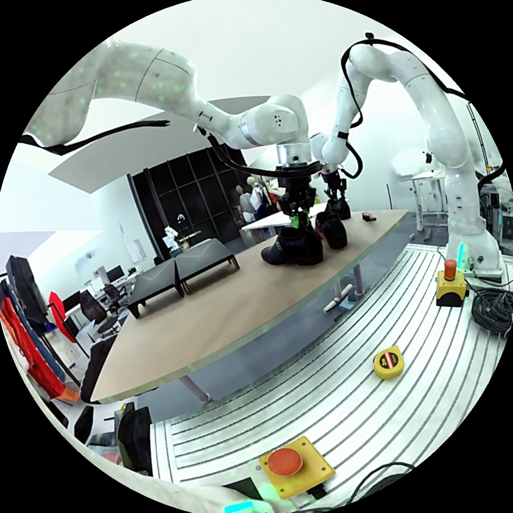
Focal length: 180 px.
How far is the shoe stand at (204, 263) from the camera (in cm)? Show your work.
True size ≈ 21.2 cm
Edge pixels: (179, 276), (230, 251)
Size in the image = sqrt((230 - 179)^2 + (276 - 251)^2) = 57 px
Distance = focal length * true size / size in the image = 180 * 21.2 / 57 = 66.9 cm
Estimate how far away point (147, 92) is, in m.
0.159
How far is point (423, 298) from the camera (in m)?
0.320
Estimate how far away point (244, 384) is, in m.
1.092
